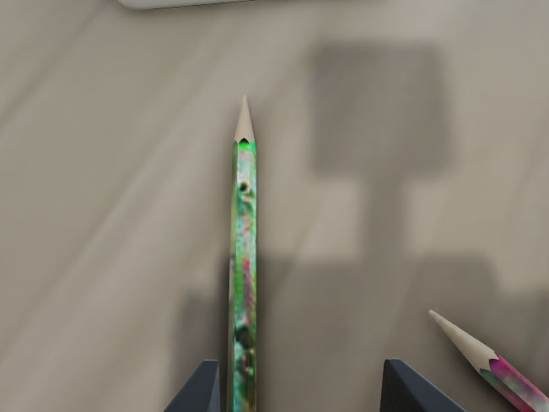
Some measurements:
**Give the horizontal offset in the image from the fingertips to the green pencil seen at 242,290. Answer in millimetres.**
left by 12 millimeters

**Give the horizontal offset in the image from the fingertips to the spot at 80,2. Answer in millimetres.**
left by 76 millimeters

**Give the horizontal offset in the image from the fingertips to the spot at 62,1. Answer in millimetres.**
left by 83 millimeters

